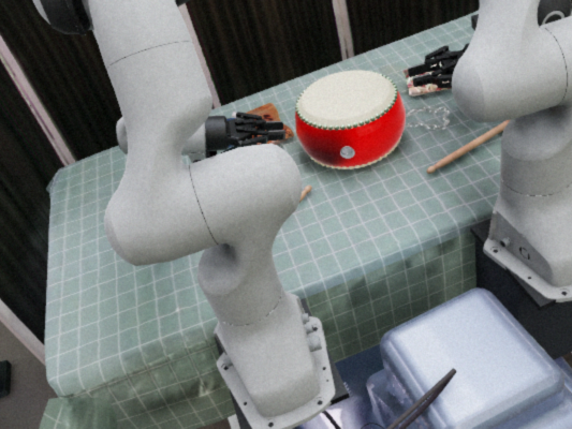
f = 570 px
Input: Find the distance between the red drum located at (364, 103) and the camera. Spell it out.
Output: one thousand one hundred seventy-six millimetres
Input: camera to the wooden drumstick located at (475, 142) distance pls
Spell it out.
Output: one thousand one hundred eighty-eight millimetres
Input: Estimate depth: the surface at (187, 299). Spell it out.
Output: one thousand ninety-one millimetres
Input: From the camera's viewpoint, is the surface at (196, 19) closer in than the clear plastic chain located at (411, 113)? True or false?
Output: false
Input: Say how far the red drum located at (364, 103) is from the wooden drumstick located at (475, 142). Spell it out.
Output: two hundred forty-nine millimetres
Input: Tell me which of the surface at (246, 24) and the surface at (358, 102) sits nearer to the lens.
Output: the surface at (358, 102)
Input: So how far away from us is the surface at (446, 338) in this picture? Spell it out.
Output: eight hundred sixty-three millimetres
